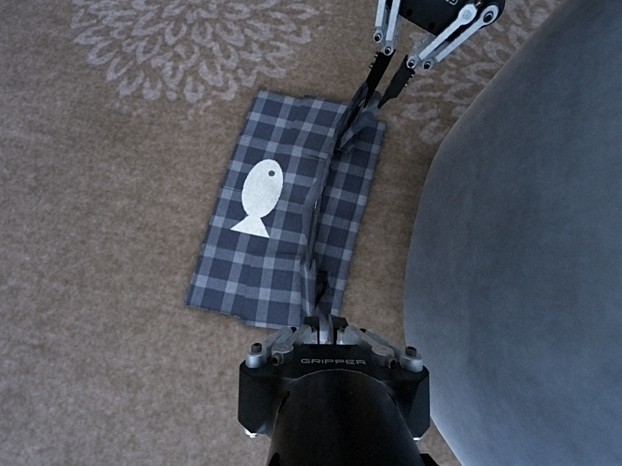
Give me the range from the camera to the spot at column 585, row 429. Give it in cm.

7.4 cm

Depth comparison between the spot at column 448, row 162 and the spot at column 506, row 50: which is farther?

the spot at column 506, row 50

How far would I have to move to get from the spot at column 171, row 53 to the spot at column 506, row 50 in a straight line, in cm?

54.1 cm

